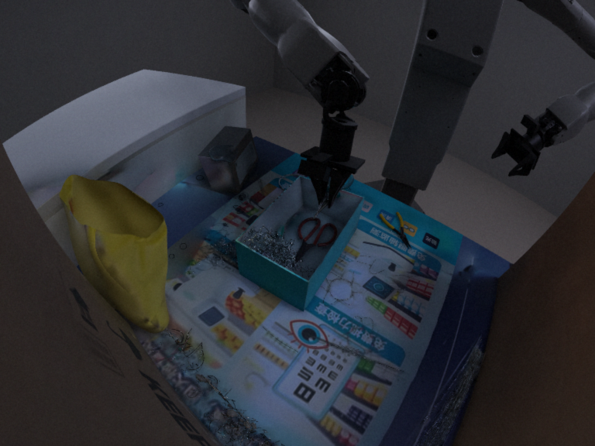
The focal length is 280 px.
| depth offset the shiny grey blob at <230, 156> relative to the spot at <110, 361> | 47.4cm |
| lens-to-yellow bag at <104, 221> distance | 51.3cm |
| distance between the red handled scissors at <301, 252> and the shiny grey blob at <230, 156> | 30.6cm |
| the spot at <449, 289> to the yellow bag at <104, 221> straight line | 81.2cm |
| the spot at <39, 157>/the spot at <589, 235> closer to camera | the spot at <589, 235> |
